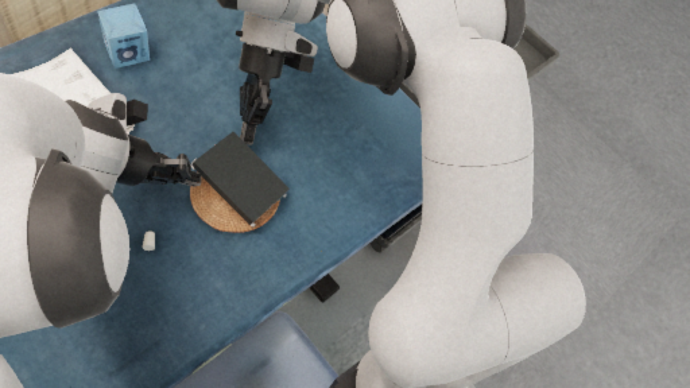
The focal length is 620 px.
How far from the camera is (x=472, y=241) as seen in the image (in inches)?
23.75

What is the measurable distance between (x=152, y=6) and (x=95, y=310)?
1.026 metres

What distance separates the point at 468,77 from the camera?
22.06 inches

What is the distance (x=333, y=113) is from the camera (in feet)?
4.061

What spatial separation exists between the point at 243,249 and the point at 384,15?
0.580 metres

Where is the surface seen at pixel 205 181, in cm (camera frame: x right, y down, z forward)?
(-24.6, -2.3, 109.7)

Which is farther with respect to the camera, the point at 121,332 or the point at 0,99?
the point at 121,332

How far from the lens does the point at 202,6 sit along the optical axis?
4.308 feet

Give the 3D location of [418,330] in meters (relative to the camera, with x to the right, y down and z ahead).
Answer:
(0.073, 0.136, 0.617)

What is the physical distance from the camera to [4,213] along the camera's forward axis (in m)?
0.372

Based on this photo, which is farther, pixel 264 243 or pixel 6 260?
pixel 264 243

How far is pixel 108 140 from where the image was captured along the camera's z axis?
0.752 m

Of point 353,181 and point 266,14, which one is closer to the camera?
point 266,14

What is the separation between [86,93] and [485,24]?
795mm

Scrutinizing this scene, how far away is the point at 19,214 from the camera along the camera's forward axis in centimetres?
37.4

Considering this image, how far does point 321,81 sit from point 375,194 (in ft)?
0.911

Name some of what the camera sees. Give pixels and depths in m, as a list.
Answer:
- flat box [247,194]: 1.063 m
- blue box [131,42]: 1.150 m

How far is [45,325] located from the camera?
401 millimetres
